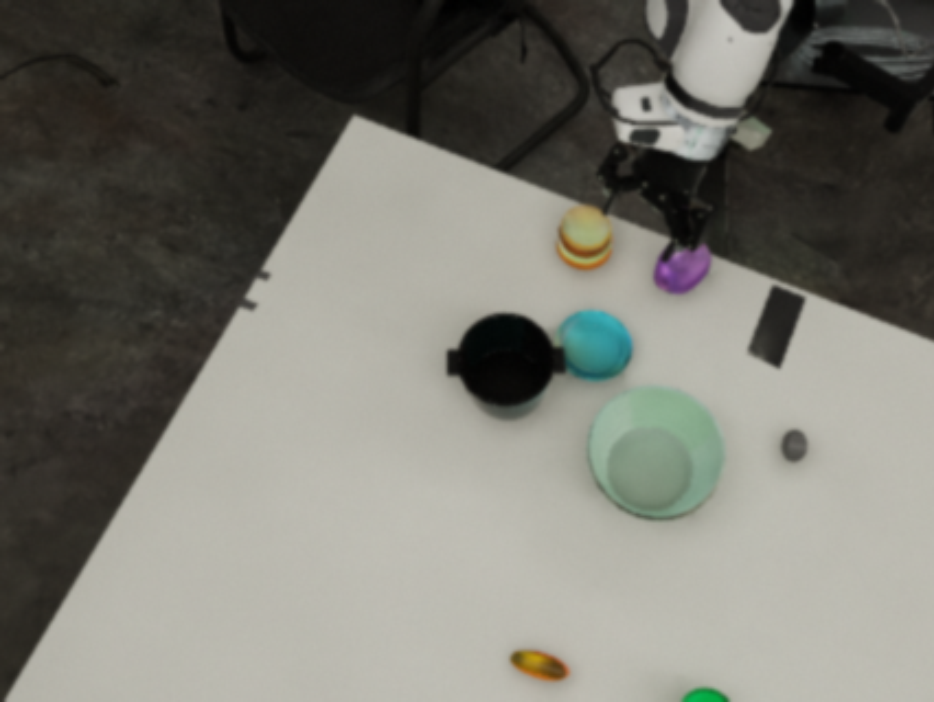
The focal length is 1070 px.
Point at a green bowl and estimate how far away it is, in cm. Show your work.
Location: (661, 455)
Edge pixels: (607, 403), (705, 502)
Apparent span = sqrt((705 - 607)**2 + (502 - 403)**2) = 139 px
True span ~ 15.9 cm
Distance = focal length * true span / apparent span = 1070 * 15.9 / 139 = 122.4 cm
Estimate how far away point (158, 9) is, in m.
2.451
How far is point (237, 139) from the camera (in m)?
2.337
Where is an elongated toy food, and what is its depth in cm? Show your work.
Location: (547, 663)
Edge pixels: (510, 655), (569, 675)
Apparent span = sqrt((569 - 510)**2 + (675 - 655)**2) = 62 px
True span ~ 6.9 cm
Distance = focal length * true span / apparent span = 1070 * 6.9 / 62 = 119.1 cm
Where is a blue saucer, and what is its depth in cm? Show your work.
Location: (599, 349)
Edge pixels: (579, 311), (610, 379)
Apparent span = sqrt((610 - 579)**2 + (379 - 311)**2) = 75 px
True span ~ 9.5 cm
Distance = focal length * true span / apparent span = 1070 * 9.5 / 75 = 135.5 cm
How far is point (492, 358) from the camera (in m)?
1.332
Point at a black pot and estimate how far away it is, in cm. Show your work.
Location: (514, 367)
Edge pixels: (469, 327), (543, 401)
Apparent span = sqrt((543 - 469)**2 + (401 - 327)**2) = 105 px
True span ~ 12.4 cm
Distance = focal length * true span / apparent span = 1070 * 12.4 / 105 = 126.4 cm
